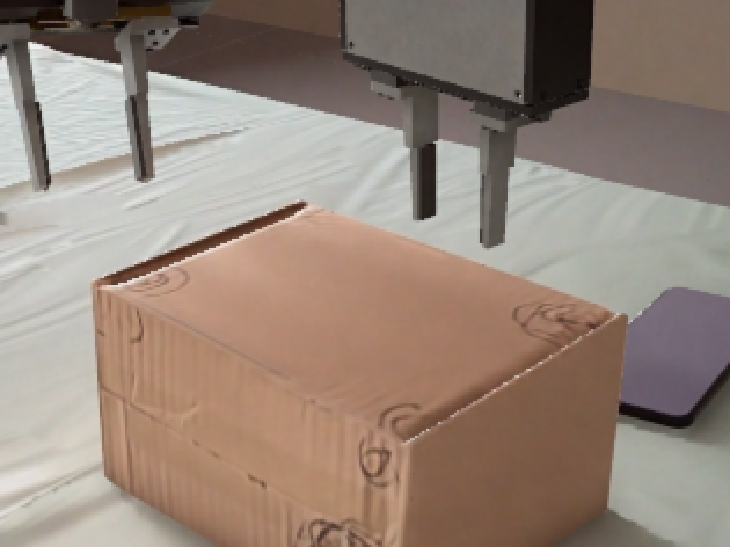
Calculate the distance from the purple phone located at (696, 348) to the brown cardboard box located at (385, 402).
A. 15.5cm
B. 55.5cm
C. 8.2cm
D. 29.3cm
D
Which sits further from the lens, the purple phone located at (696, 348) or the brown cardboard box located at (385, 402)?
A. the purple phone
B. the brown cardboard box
A
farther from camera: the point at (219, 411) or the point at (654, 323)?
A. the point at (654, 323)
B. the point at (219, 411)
A
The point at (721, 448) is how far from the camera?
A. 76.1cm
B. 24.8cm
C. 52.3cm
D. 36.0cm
A
